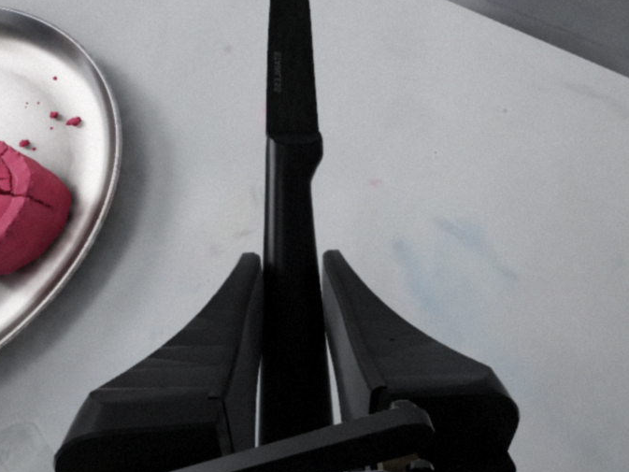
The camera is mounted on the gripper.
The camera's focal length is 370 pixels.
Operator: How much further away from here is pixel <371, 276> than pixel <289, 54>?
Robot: Approximately 0.053 m.
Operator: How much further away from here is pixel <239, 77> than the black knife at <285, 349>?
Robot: Approximately 0.139 m.
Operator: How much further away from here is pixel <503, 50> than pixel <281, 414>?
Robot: Approximately 0.158 m.
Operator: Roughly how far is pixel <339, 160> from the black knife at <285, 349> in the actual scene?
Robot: Approximately 0.147 m.
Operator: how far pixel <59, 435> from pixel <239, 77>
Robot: Approximately 0.230 m.
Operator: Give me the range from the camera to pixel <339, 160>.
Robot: Approximately 0.233 m.
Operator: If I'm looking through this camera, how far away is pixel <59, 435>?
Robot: Approximately 0.180 m.
